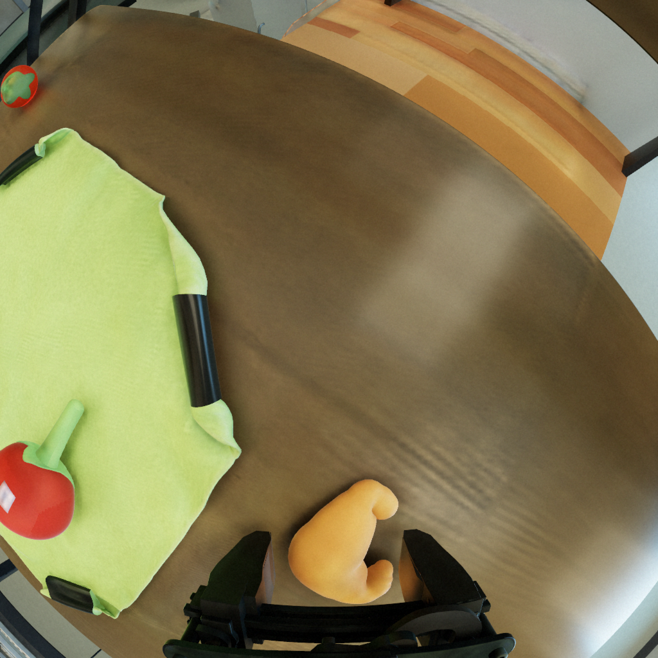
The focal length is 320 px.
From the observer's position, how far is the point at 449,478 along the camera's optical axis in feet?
0.42

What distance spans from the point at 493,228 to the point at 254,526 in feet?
0.58

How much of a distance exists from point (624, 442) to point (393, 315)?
0.542 feet

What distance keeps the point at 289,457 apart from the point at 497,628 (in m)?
0.18

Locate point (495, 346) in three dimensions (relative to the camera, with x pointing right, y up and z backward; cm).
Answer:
(7.4, -0.8, -13.1)

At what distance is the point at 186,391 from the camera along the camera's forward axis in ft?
0.42

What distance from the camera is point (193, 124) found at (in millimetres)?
139

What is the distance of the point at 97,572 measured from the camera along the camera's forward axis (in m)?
0.12

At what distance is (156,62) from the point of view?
14.4 cm

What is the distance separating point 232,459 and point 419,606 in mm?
93

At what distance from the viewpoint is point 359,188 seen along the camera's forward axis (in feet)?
0.45

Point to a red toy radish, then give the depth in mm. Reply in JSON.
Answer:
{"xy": [34, 506], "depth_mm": 86}

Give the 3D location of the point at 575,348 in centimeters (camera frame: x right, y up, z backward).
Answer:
(12.4, -1.0, -13.0)

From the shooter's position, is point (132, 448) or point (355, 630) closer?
point (355, 630)

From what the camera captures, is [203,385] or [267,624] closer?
[267,624]

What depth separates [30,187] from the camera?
13.8 centimetres

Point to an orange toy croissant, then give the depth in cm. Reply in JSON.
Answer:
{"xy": [357, 509], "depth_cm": 11.1}

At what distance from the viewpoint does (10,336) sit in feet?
0.43

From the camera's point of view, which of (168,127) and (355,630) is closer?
(355,630)
